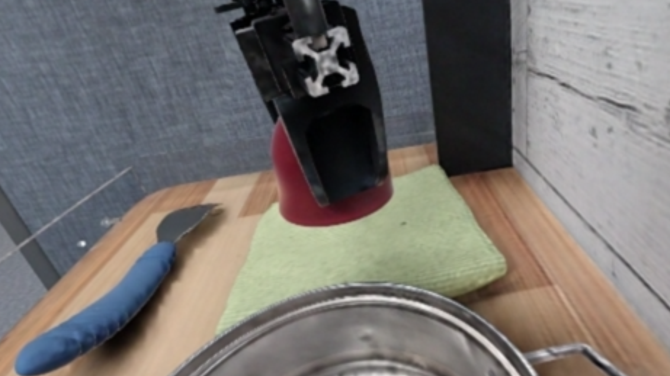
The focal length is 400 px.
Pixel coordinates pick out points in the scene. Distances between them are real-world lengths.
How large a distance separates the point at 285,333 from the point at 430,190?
0.12 meters

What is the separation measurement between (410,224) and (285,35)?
11.8cm

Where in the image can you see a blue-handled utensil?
[42, 359]

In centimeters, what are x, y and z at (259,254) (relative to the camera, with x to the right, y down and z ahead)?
(-3.2, 3.0, 19.0)

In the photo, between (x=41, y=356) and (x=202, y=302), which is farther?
(x=202, y=302)

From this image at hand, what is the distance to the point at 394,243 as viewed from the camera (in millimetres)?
171

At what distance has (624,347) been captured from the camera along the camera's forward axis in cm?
11.2

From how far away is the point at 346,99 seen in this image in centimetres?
9.6

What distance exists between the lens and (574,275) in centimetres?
14.3

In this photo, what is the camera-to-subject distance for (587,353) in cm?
8.8

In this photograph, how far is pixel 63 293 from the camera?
218 mm

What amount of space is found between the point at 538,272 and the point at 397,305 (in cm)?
7.0

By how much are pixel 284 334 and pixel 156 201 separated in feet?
0.67

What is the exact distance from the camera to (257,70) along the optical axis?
89 mm

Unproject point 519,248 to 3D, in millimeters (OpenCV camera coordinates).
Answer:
(81, 27, 164)

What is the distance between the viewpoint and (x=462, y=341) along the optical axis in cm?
10.4

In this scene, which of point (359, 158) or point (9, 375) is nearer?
point (359, 158)

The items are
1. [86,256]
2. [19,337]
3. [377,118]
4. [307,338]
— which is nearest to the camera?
[377,118]
